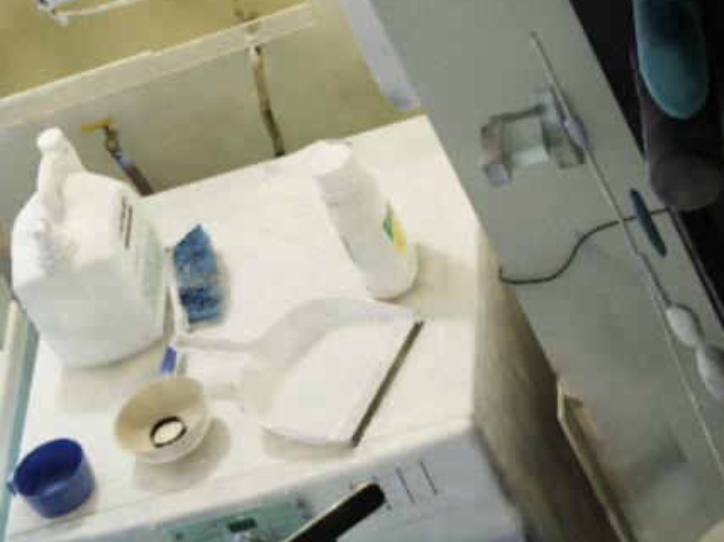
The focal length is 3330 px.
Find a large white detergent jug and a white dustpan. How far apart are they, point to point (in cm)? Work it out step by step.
Large white detergent jug: pixel (82, 259), depth ≈ 457.1 cm
White dustpan: pixel (328, 383), depth ≈ 446.9 cm
Difference in the image plane ≈ 37.8 cm
Depth difference = 457.1 − 446.9 = 10.2 cm
Total distance = √(difference in the image plane² + depth difference²) = √(37.8² + 10.2²) = 39.2 cm
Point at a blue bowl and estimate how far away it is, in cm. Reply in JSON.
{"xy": [70, 478], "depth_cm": 453.5}
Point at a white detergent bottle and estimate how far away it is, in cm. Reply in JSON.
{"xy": [378, 248], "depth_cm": 449.7}
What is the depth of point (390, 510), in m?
4.366
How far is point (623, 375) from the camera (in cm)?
430.1
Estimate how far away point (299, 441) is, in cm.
440.7
